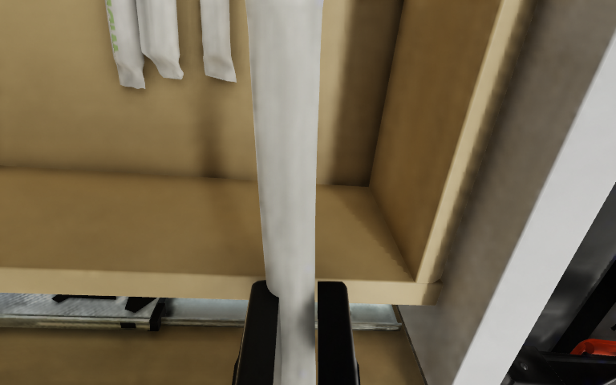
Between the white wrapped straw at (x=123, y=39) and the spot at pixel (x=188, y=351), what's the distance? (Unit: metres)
0.161 m

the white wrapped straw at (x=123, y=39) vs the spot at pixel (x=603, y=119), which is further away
The white wrapped straw at (x=123, y=39)

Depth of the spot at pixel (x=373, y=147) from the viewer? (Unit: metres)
0.187 m

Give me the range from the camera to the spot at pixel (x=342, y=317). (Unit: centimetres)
6.7 cm

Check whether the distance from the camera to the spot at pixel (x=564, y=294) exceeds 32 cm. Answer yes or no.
No

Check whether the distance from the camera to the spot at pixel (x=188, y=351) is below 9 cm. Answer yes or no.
No

